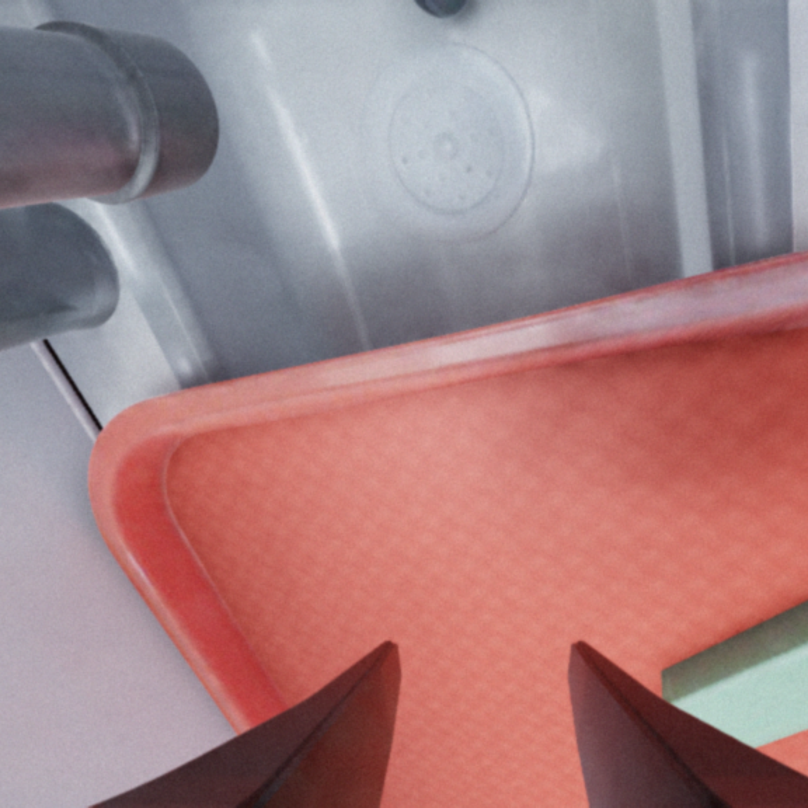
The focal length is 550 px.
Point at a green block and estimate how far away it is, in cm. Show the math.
Pixel: (758, 679)
Edge pixels: (757, 624), (807, 729)
Size in pixels = √((807 - 757)² + (729 - 624)²) = 116 px
Actual size ≈ 3.2 cm
Distance = focal length × actual size / size in pixels = 550 × 3.2 / 116 = 15.2 cm
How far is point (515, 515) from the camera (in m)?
0.169
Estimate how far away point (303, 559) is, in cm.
20.0
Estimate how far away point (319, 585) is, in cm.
20.4
